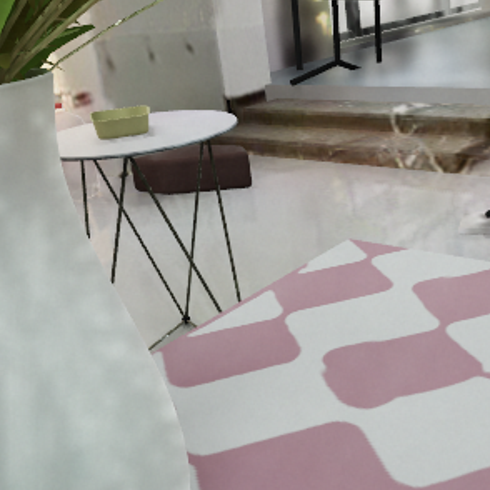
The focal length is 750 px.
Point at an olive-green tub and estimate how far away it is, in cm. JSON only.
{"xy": [114, 125], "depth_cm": 181.9}
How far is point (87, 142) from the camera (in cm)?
182.9
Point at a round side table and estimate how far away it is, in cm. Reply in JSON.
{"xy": [182, 122], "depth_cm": 196.1}
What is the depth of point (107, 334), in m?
0.270
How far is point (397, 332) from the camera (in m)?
0.493
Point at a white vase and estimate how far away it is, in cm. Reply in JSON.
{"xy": [95, 452], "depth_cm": 26.0}
